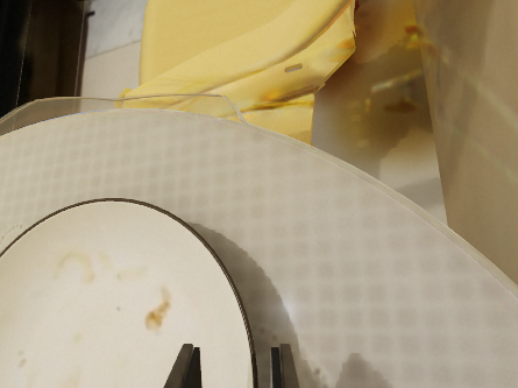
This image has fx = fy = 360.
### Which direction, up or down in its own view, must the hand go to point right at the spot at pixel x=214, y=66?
Up

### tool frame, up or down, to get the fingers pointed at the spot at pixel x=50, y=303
Down

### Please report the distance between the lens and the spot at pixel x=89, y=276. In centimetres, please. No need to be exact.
23 cm

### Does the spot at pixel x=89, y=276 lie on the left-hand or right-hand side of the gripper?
Left

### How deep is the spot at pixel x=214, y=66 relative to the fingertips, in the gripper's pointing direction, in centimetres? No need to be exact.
31 cm

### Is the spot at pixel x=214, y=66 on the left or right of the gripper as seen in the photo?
Left

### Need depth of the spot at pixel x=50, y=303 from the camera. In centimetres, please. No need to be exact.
24 cm

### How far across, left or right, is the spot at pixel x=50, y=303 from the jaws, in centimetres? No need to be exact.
Left by 13 cm

